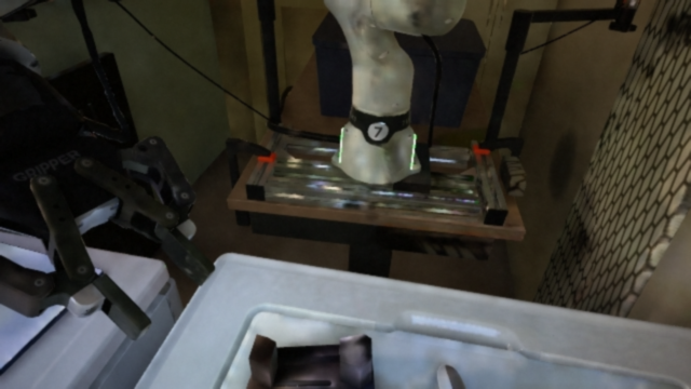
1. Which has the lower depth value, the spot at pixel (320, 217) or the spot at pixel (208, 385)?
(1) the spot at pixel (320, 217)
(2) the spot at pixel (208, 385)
(2)
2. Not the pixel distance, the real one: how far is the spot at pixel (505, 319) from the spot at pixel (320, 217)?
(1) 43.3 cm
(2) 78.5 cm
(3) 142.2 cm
(1)
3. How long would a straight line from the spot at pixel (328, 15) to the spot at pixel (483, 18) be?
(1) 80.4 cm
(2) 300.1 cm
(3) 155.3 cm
(1)
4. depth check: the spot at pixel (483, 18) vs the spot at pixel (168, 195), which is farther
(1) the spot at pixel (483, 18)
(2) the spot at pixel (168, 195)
(1)
